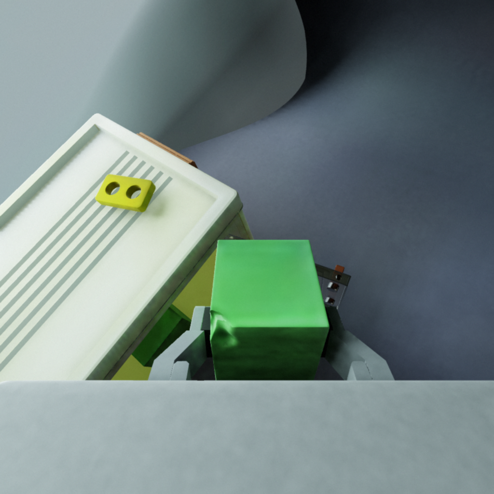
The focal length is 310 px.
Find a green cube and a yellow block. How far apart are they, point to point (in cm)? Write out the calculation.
Green cube: at (248, 301), depth ≈ 13.1 cm
Yellow block: at (140, 203), depth ≈ 24.0 cm
Gap in the image plane ≈ 10.0 cm
Depth gap = 24.0 − 13.1 = 10.9 cm
Total distance = √(gap in the image plane² + depth gap²) = √(10.0² + 10.9²) = 14.8 cm
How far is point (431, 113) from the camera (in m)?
0.433
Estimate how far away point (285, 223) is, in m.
0.408
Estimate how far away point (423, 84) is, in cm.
45.5
